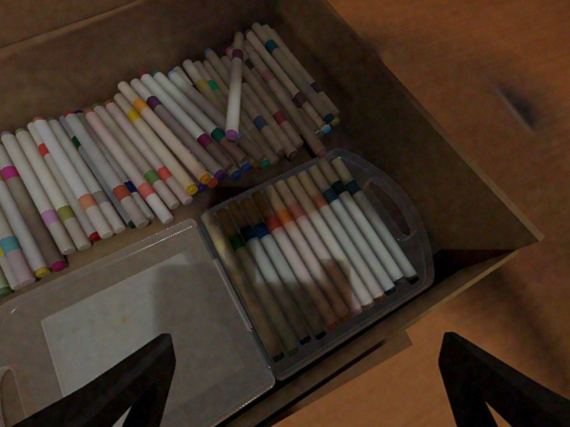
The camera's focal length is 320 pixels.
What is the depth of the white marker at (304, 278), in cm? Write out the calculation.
Actual size: about 12.6 cm
Edges: (255, 191), (334, 329)
Size in the image = sqrt((334 - 255)^2 + (329 - 191)^2) = 159 px
Distance = focal length * actual size / size in the image = 320 * 12.6 / 159 = 25.4 cm
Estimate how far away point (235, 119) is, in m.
0.268
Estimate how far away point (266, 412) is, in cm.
18.6
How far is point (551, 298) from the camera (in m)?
0.767
